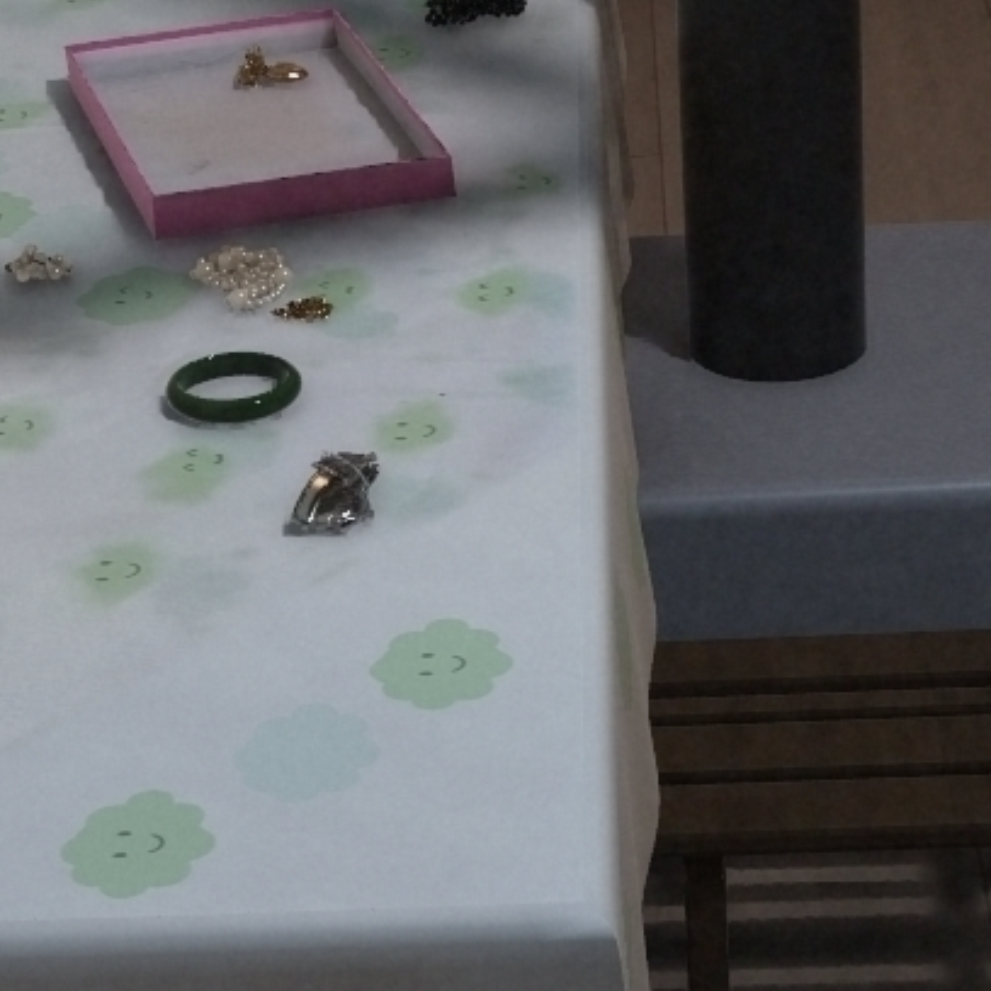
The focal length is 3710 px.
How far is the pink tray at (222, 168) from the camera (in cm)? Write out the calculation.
Physical span: about 20.2 cm
Edges: (102, 144), (407, 100)
Span in the image = sqrt((407 - 102)^2 + (144 - 100)^2) = 308 px
Depth = focal length * physical span / span in the image = 3710 * 20.2 / 308 = 243.3 cm
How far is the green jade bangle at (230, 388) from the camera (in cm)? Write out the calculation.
Physical span: about 7.6 cm
Edges: (165, 388), (300, 388)
Span in the image = 300 - 165 = 135 px
Depth = focal length * physical span / span in the image = 3710 * 7.6 / 135 = 208.9 cm
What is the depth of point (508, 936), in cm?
157.5
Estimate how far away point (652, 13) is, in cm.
424.0
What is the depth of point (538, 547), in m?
1.887
